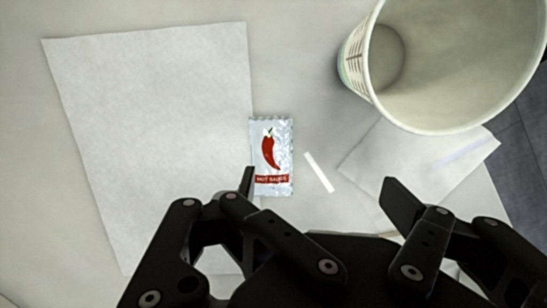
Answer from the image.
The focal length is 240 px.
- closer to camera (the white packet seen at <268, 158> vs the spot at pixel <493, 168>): white packet seen at <268, 158>
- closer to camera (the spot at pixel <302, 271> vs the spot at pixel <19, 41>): spot at pixel <302, 271>
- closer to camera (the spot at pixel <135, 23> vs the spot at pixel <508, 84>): spot at pixel <508, 84>
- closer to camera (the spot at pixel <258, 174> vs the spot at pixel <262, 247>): spot at pixel <262, 247>
